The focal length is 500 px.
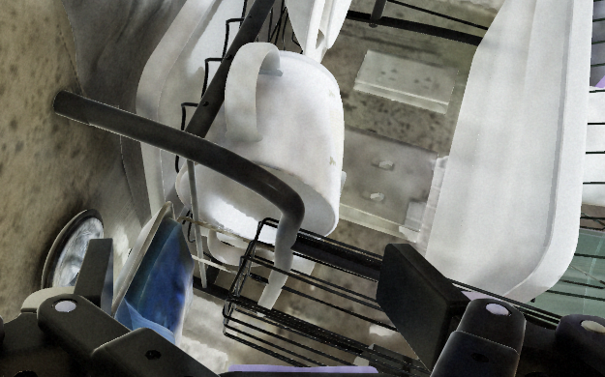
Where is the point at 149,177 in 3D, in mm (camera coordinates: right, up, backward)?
(-111, 8, -343)

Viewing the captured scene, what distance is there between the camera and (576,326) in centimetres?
12.9

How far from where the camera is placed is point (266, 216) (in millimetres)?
378

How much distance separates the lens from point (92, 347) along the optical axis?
0.088 meters

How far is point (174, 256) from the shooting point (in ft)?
1.005

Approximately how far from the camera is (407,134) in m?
0.651

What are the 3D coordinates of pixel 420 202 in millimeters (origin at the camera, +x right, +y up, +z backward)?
(117, -17, -594)

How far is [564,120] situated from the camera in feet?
1.113

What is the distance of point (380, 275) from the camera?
0.562ft

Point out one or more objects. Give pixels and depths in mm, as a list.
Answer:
- dish rack [545, 24]: 415 mm

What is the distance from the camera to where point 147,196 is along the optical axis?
1.529 ft

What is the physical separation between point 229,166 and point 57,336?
0.571ft
